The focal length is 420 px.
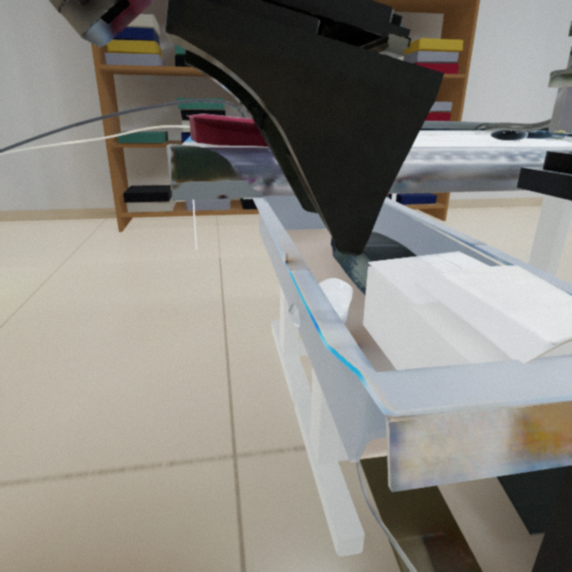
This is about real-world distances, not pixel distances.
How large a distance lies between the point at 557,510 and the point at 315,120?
37.7 cm

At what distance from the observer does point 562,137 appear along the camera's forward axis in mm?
583

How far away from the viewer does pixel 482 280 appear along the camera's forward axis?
18.2 cm

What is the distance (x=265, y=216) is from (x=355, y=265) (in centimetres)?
7.6

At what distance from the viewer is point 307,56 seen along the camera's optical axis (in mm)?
146

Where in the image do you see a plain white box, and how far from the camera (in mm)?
[507, 300], 162 mm

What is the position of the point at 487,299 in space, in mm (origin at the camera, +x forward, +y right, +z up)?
(165, 79, -5)

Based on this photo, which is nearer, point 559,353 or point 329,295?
point 559,353

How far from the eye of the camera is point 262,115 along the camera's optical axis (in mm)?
251

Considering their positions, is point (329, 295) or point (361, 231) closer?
point (361, 231)

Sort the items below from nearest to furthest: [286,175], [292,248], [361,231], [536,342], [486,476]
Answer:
1. [486,476]
2. [536,342]
3. [361,231]
4. [292,248]
5. [286,175]

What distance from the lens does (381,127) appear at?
0.541 ft

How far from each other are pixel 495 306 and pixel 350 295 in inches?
4.45

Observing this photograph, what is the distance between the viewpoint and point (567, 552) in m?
0.337

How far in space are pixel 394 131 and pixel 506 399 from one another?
0.354 ft

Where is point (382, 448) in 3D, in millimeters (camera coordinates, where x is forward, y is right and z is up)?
(143, 33, -56)

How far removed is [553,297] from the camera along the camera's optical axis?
0.161 metres

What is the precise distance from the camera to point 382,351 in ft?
0.688
